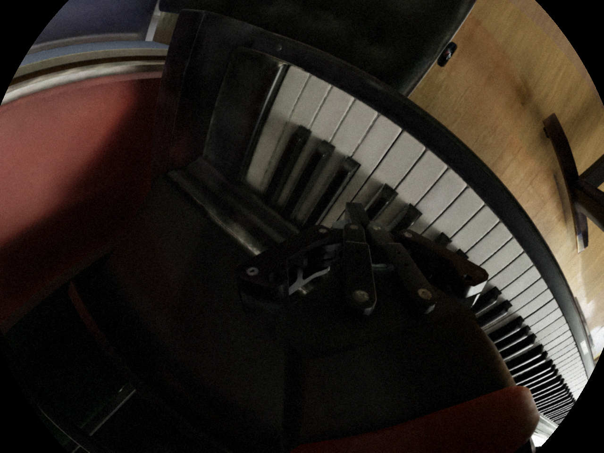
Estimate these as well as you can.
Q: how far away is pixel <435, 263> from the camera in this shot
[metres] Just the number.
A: 0.104
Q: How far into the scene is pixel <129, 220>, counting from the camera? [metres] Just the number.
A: 0.446
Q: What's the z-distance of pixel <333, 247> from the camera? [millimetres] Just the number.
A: 121
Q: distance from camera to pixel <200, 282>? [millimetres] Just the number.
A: 195
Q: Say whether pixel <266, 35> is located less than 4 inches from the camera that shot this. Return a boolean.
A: False
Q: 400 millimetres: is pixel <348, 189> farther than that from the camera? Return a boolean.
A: False
